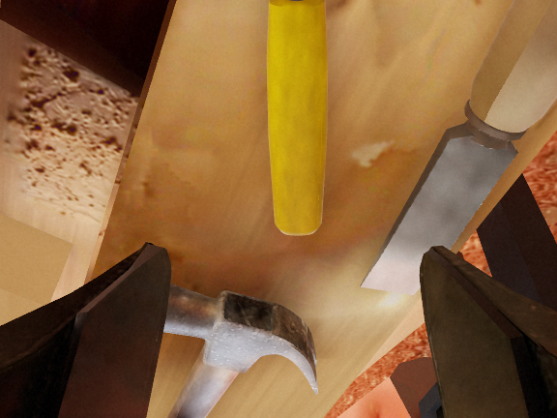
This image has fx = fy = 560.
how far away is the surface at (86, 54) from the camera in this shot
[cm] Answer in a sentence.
The camera depth at the surface at (86, 54) is 44.6 centimetres.
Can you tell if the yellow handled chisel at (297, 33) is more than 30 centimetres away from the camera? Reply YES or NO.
NO
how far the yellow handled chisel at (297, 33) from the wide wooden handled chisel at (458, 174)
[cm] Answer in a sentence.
The distance of the yellow handled chisel at (297, 33) from the wide wooden handled chisel at (458, 174) is about 9.6 centimetres.
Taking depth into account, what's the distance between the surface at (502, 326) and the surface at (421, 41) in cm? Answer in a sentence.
The surface at (502, 326) and the surface at (421, 41) are 15.6 centimetres apart.
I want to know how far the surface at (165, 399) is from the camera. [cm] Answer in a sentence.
The surface at (165, 399) sits 40.5 centimetres from the camera.
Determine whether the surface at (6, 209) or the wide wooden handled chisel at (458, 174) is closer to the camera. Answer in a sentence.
Between the surface at (6, 209) and the wide wooden handled chisel at (458, 174), the one that comes first in depth is the wide wooden handled chisel at (458, 174).
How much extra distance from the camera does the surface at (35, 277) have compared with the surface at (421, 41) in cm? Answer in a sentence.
How much farther the surface at (35, 277) is than the surface at (421, 41) from the camera: 30.0 centimetres.
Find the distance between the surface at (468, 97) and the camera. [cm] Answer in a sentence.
Looking through the camera, the surface at (468, 97) is about 23.6 centimetres away.
